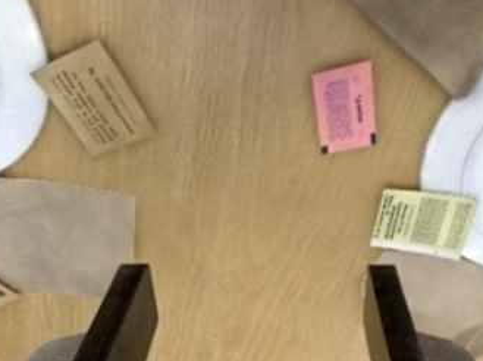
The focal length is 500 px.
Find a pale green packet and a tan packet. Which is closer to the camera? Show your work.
Pale green packet: pixel (433, 229), depth ≈ 34.5 cm
Tan packet: pixel (88, 104), depth ≈ 29.3 cm
Compare the depths: 29.3 < 34.5
Answer: tan packet
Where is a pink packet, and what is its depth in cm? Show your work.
Pixel: (354, 87)
Edge pixels: (317, 110), (374, 103)
Size in pixels = sqrt((374 - 317)^2 + (110 - 103)^2) = 57 px
True size ≈ 3.3 cm
Depth = focal length * true size / size in pixels = 500 * 3.3 / 57 = 28.9 cm
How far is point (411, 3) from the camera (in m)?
0.259
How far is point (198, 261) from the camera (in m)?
0.376
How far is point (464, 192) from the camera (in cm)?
32.7
